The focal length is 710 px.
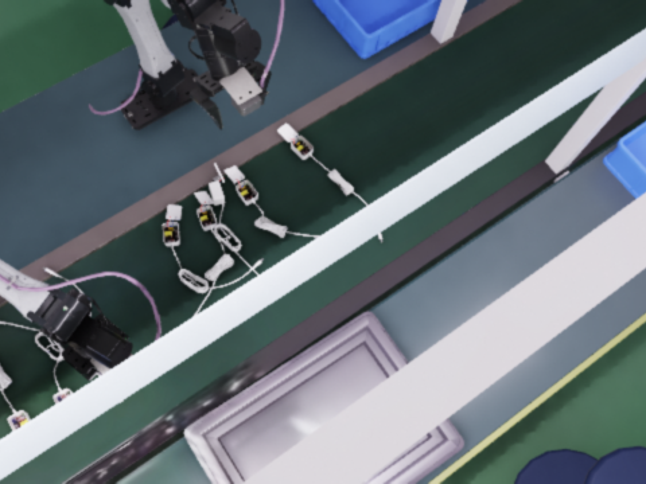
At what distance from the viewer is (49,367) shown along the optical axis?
144.2cm

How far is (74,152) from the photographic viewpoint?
1623mm

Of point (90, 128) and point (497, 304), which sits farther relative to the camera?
point (90, 128)

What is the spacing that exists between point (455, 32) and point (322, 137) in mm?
462

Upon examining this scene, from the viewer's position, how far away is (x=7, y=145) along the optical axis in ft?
5.301

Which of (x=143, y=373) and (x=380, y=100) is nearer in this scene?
(x=143, y=373)

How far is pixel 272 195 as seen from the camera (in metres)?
1.621

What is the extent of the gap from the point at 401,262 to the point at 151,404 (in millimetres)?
615

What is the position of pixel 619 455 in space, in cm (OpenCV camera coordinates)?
(72.3, 51.9, 174.0)

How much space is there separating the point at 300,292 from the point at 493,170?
1.813 feet

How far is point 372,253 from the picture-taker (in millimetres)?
1589

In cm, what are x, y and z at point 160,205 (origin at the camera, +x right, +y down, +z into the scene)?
(-36.4, -8.3, 158.0)

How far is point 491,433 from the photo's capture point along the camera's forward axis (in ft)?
4.757

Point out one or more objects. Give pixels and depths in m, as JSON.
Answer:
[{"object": "white adapter", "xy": [170, 234], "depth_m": 1.545}]

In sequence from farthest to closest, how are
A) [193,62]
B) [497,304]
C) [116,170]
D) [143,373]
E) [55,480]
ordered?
[193,62] > [116,170] > [55,480] > [143,373] > [497,304]

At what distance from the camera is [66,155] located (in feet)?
5.311

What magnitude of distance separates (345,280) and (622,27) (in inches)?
40.49

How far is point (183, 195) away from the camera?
1593 mm
